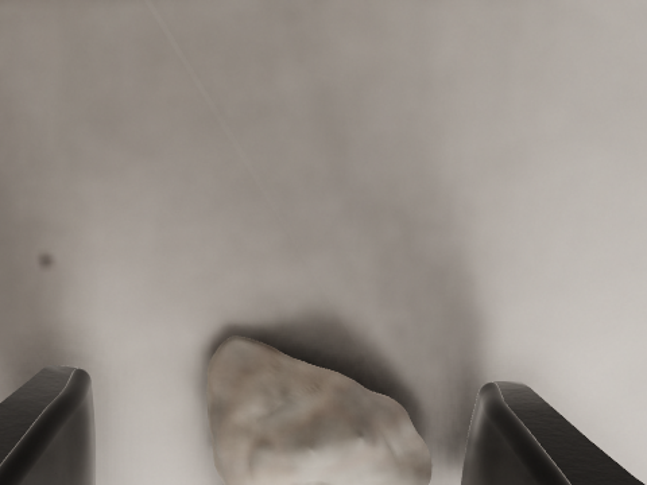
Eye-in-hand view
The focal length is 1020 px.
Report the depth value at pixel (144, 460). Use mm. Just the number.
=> 136
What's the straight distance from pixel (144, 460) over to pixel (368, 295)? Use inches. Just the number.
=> 1.5
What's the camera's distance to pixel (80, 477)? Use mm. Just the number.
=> 112
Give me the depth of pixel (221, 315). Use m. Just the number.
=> 0.132
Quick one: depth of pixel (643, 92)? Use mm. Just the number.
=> 128
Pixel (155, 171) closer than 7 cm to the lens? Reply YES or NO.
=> NO.
